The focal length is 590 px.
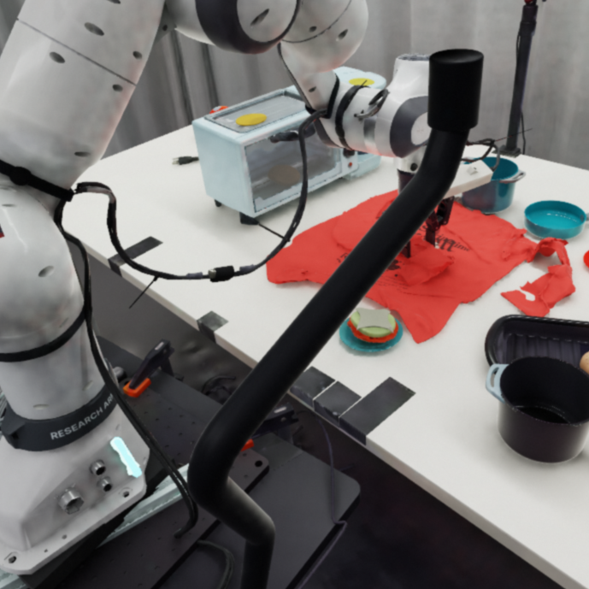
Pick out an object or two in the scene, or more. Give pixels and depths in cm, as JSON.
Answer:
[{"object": "black pot", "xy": [543, 417], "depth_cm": 78.4}, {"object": "teal frying pan", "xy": [550, 220], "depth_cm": 117.9}, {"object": "light blue toaster oven", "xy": [235, 170], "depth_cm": 121.2}, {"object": "grey griddle tray", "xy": [279, 108], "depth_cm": 129.7}]

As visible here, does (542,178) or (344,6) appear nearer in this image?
(344,6)

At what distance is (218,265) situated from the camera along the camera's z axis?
1.18 m

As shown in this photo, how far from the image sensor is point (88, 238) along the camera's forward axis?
4.337 ft

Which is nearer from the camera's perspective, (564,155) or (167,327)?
(564,155)

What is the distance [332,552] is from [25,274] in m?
1.26

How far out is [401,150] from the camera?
2.840 ft

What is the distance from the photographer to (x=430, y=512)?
156.5 cm

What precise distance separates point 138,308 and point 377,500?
51.55 inches

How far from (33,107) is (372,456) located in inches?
57.23

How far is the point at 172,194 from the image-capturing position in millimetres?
1460

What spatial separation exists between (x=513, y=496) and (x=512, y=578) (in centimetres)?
86.8

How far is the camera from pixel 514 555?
1448 mm

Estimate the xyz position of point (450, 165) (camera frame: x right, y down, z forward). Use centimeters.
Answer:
(9.9, -8.2, 37.1)

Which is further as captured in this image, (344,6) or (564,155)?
(564,155)

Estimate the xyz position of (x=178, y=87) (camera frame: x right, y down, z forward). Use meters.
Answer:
(-0.521, -0.927, 2.645)

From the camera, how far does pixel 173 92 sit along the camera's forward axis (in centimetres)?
264.9

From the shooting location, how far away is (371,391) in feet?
2.81
